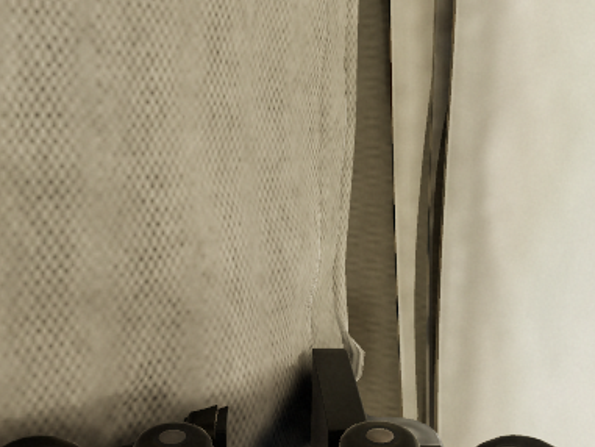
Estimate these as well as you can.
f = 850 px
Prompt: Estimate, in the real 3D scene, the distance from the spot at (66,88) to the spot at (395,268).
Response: ~7.2 inches

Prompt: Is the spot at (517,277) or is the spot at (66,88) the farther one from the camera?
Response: the spot at (517,277)

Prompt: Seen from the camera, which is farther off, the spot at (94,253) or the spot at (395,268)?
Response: the spot at (395,268)

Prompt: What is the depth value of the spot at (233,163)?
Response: ~6.0 inches

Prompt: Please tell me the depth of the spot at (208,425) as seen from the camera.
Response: ~5.4 inches

